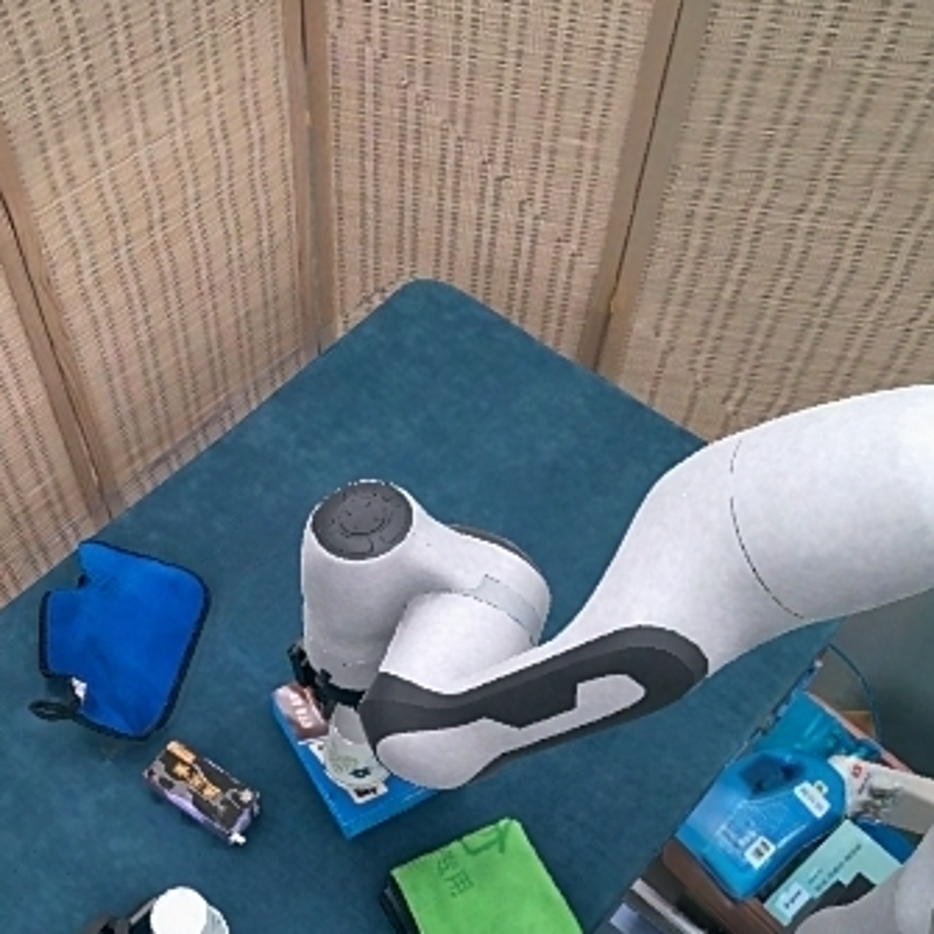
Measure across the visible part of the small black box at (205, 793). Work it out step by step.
Real span ≈ 11.4 cm
Opposite edges: (156, 760), (248, 822)
Span in the image = √((248 - 156)² + (822 - 760)²) = 111 px
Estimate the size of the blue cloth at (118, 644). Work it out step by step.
Real span ≈ 17.7 cm
Opposite edges: (39, 618), (189, 668)
Span in the image = √((189 - 39)² + (668 - 618)²) = 158 px
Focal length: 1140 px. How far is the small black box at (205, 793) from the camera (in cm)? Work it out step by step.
Depth = focal length · real span / span in the image = 1140 · 11.4 / 111 = 117.1 cm
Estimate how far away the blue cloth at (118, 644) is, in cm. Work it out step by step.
Depth = focal length · real span / span in the image = 1140 · 17.7 / 158 = 127.7 cm
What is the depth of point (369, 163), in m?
1.73
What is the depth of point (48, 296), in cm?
152.9
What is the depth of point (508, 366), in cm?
148.8
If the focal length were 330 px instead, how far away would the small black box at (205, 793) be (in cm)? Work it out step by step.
Depth = focal length · real span / span in the image = 330 · 11.4 / 111 = 33.9 cm
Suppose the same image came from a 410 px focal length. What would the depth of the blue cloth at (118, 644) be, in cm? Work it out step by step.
Depth = focal length · real span / span in the image = 410 · 17.7 / 158 = 45.9 cm
